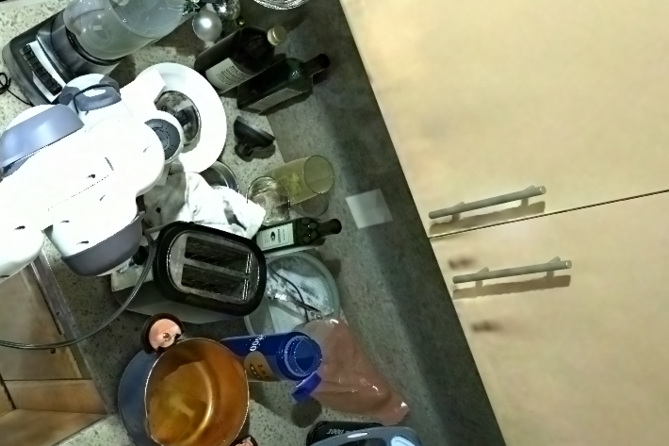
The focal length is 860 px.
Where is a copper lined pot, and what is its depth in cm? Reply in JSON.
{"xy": [188, 410], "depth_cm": 173.1}
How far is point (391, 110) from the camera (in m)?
1.288
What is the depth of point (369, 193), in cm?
177.0
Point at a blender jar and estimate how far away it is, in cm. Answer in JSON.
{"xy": [149, 1], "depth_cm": 148.7}
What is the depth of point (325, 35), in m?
1.690
